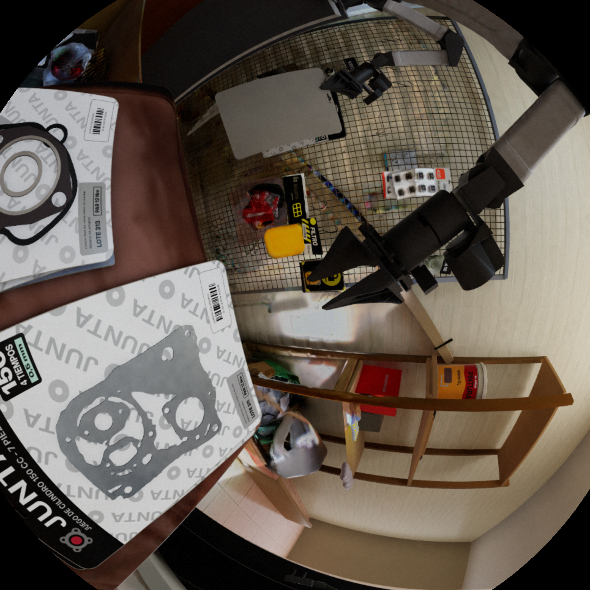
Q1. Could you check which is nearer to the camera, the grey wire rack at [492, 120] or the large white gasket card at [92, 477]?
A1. the large white gasket card

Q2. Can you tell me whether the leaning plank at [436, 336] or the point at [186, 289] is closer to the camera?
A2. the point at [186, 289]

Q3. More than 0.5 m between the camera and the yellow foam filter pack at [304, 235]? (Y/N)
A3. Y

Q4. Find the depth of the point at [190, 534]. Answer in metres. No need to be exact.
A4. 0.36 m

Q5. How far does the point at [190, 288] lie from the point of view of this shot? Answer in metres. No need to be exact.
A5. 0.24 m

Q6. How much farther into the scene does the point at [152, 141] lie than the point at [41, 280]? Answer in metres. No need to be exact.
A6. 0.08 m

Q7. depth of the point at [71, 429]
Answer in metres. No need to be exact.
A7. 0.11 m

